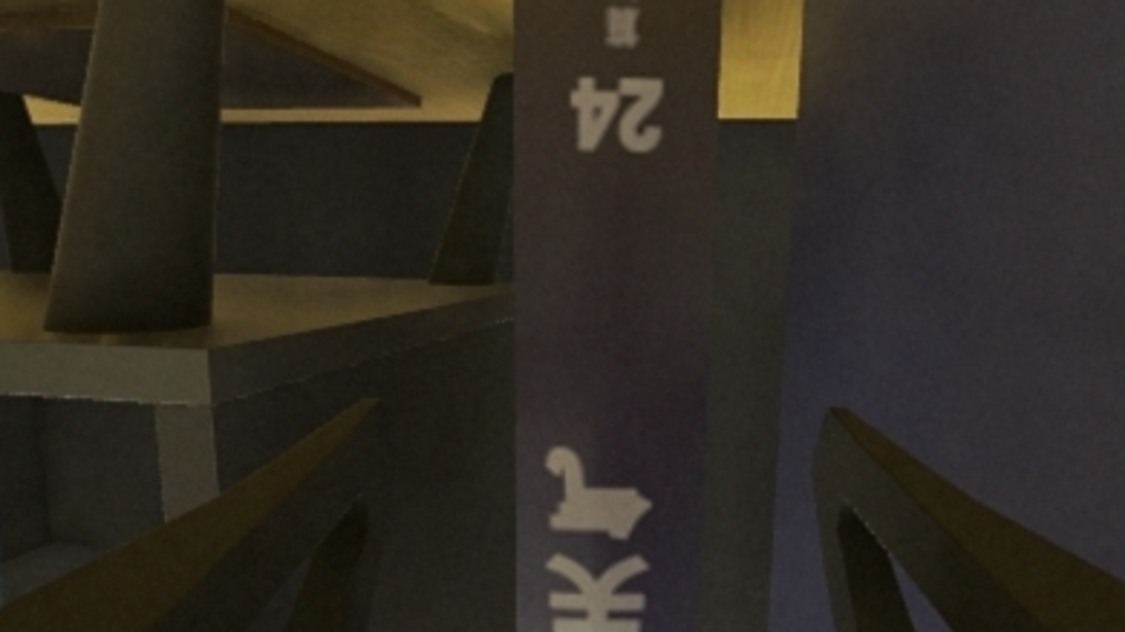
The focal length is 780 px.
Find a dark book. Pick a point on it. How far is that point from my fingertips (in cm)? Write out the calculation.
Where the fingertips would meet: pixel (605, 433), depth ≈ 12.2 cm
Dark book: pixel (630, 448), depth ≈ 14.2 cm
Forward = object depth − fingertip depth = 14.2 − 12.2 = 2.0 cm
Right of the fingertips ≈ 0.4 cm
Down from the fingertips ≈ 0.4 cm
Total distance = √(forward² + right² + down²) = √(2.0² + 0.4² + 0.4²) = 2.1 cm
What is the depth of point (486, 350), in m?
0.365
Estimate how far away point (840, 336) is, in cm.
23.9
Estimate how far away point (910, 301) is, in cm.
20.4
